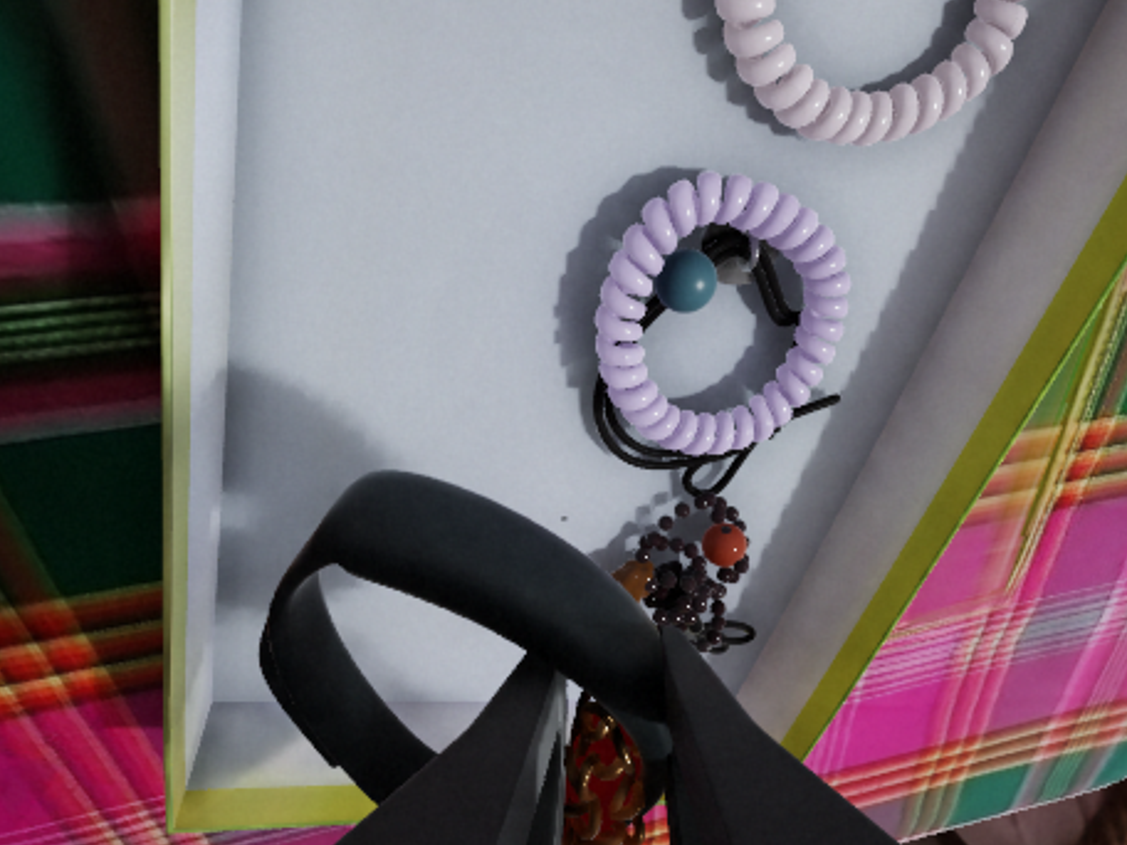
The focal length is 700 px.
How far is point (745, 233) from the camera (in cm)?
13.6
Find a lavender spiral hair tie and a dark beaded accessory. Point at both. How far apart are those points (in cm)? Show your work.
Lavender spiral hair tie: pixel (811, 243), depth ≈ 13.2 cm
Dark beaded accessory: pixel (680, 611), depth ≈ 17.0 cm
Offset across the image ≈ 8.1 cm
Depth offset = 17.0 - 13.2 = 3.8 cm
Distance = √(offset across the image² + depth offset²) = √(8.1² + 3.8²) = 8.9 cm
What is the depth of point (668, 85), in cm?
12.4
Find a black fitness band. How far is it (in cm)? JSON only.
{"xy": [562, 591], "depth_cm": 9.1}
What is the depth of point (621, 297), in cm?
12.9
